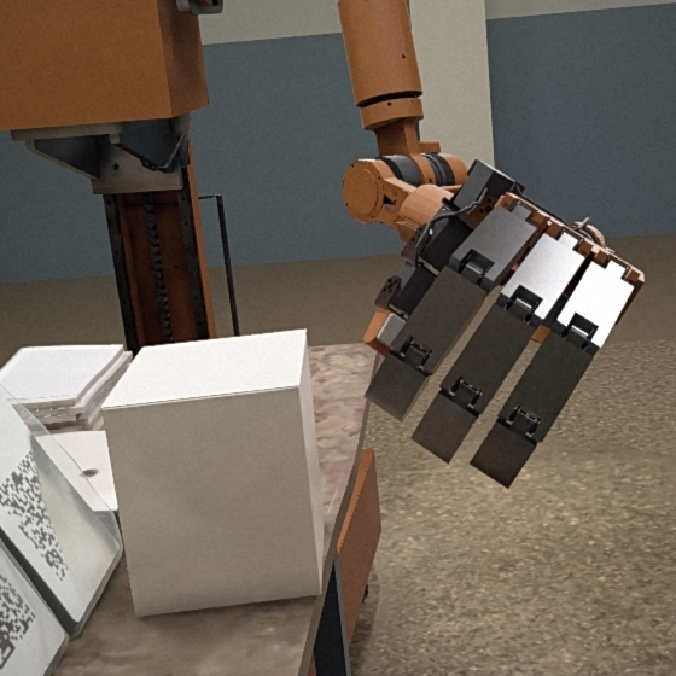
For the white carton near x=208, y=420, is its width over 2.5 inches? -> Yep
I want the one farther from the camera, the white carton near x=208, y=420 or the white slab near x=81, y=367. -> The white slab
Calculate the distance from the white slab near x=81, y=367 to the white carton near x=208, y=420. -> 15.4 inches
